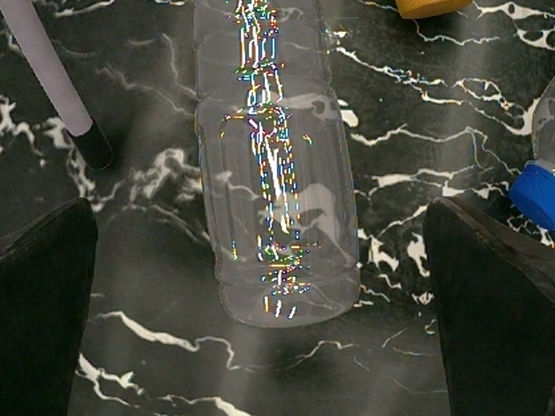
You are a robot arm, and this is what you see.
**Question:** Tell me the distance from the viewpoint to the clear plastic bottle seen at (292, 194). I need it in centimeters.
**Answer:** 15.2

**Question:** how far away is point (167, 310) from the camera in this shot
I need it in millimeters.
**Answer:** 227

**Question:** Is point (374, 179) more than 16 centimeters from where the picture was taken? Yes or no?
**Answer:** yes

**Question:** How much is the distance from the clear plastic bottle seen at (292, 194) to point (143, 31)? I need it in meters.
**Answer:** 0.145

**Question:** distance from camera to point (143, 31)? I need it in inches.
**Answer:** 8.7

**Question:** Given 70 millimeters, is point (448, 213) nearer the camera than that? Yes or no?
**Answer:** no

